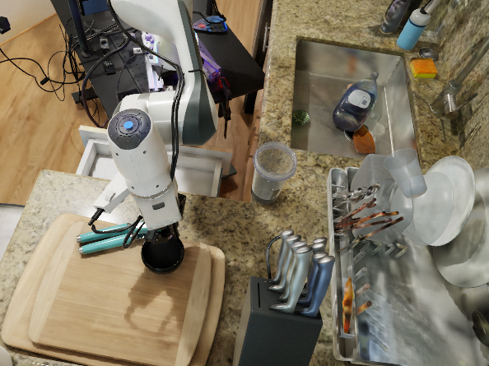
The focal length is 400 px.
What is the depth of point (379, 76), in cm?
152.6
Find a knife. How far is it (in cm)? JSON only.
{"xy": [295, 281], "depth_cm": 66.6}
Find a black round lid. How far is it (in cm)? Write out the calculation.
Position in the image: (162, 258)
Opposite edges: (141, 259), (184, 253)
Apparent span = √((184 - 141)² + (259 - 253)²) = 43 px
Physical span ≈ 9.3 cm
Depth = focal length × physical span / apparent span = 400 × 9.3 / 43 = 86.5 cm
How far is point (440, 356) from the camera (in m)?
0.875
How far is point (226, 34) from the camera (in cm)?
158.2
